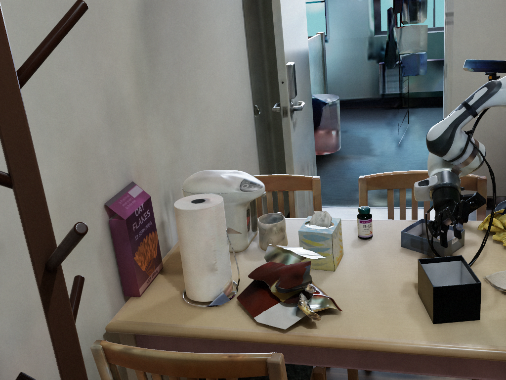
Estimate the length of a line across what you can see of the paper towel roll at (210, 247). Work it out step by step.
Real span ≈ 32.3 cm
Endpoints: (203, 194), (219, 305)
Span in pixels = sqrt((219 - 203)^2 + (305 - 194)^2) = 112 px
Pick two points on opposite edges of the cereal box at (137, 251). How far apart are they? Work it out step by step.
Real span ≈ 32.0 cm
Endpoints: (124, 187), (146, 288)
Span in pixels = sqrt((146 - 124)^2 + (288 - 187)^2) = 103 px
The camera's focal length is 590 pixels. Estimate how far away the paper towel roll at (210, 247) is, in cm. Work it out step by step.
Distance from the camera = focal length * real span / span in pixels = 590 * 32.3 / 112 = 170.2 cm
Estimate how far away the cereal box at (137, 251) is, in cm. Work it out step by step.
Distance from the camera = focal length * real span / span in pixels = 590 * 32.0 / 103 = 183.3 cm
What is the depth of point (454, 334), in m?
1.461
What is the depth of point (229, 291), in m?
1.734
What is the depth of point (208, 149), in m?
2.523
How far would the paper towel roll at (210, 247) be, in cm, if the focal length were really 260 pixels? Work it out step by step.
Distance from the camera = focal length * real span / span in pixels = 260 * 32.3 / 112 = 75.0 cm
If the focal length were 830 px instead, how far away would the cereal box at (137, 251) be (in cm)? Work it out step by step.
Distance from the camera = focal length * real span / span in pixels = 830 * 32.0 / 103 = 257.9 cm
